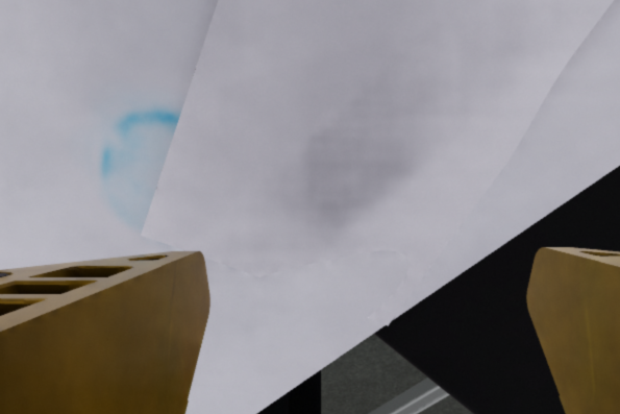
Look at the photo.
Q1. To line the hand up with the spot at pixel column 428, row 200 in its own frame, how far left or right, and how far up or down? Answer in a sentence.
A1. To line the gripper up with the spot at pixel column 428, row 200 in its own frame, it should move 2.6 cm right and 1.3 cm down.

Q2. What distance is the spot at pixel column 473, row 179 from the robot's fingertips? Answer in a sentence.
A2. Measured from the fingertips, the spot at pixel column 473, row 179 is 8.4 cm away.

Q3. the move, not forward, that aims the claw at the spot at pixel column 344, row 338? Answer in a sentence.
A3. The sideways and vertical offset from the gripper's axis to the spot at pixel column 344, row 338 is 0.3 cm left and 8.0 cm down.

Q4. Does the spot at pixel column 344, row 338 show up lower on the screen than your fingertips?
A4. Yes.

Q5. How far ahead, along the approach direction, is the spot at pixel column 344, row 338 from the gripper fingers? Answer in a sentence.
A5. The fingertips would draw level with the spot at pixel column 344, row 338 after a forward move of 8.0 cm.

